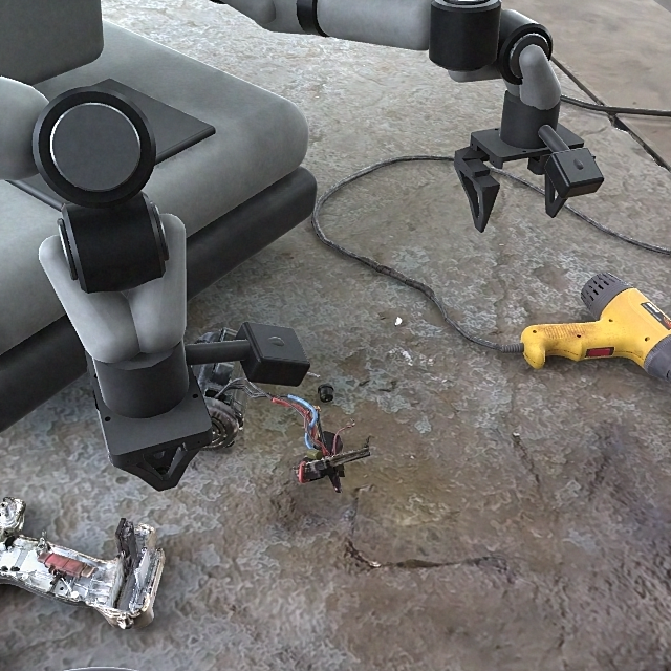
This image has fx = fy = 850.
Q: How far is the surface at column 615, row 125 from the yellow heat gun located at column 624, row 315? Roughly is fine. Write numbers in words.
A: Sixty centimetres.
Q: I need to know if the grey power cord located at column 333, row 189 is closer than 200 centimetres to the camera. Return a boolean.
A: True
Q: Could you tell me how far apart the surface at column 267, row 640 and the grey power cord located at column 333, row 189 really are? Roughly is fine. Write numbers in words.
A: Sixty-six centimetres.
Q: Camera distance of the surface at column 52, row 309? Roughly is fine. Write numbers in words.
A: Seventy-one centimetres.
Q: What's farther from the viewpoint: the surface at column 151, row 59 or the surface at column 267, row 640?
A: The surface at column 151, row 59.
Q: is the yellow heat gun located at column 624, row 315 more distant from the lens than the surface at column 0, row 393
Return a boolean.
A: True
Q: The surface at column 615, row 125: less than 70 centimetres from camera? Return a boolean.
A: False
